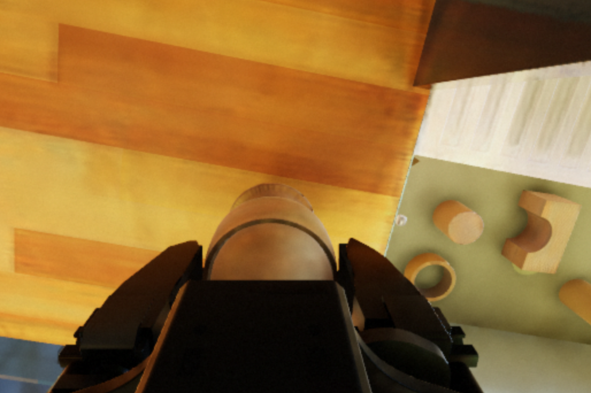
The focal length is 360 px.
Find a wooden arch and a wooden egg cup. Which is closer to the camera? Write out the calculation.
Wooden arch: pixel (547, 249), depth ≈ 28.8 cm
Wooden egg cup: pixel (248, 207), depth ≈ 12.7 cm
Depths: 12.7 < 28.8
Closer to the camera: wooden egg cup
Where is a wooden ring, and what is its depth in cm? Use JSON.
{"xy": [417, 263], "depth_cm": 31.0}
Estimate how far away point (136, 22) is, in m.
0.184
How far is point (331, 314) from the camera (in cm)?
5.3
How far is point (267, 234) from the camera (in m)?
0.108
